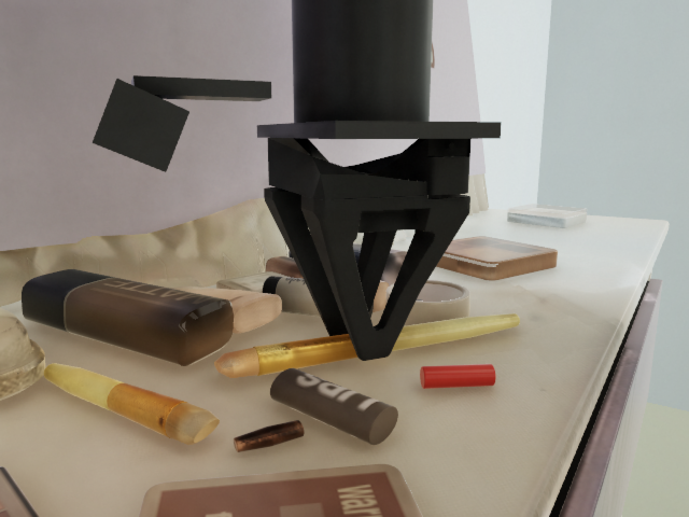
depth reading for the yellow makeup brush at (x=163, y=416): 18 centimeters
lens-to-brown makeup palette at (x=465, y=253) distance: 42 centimeters
sensor-to-dark grey cylinder at (x=342, y=409) distance: 19 centimeters
farther of the small dark brown cylinder at (x=268, y=435) and the brown foundation bottle at (x=170, y=321): the brown foundation bottle
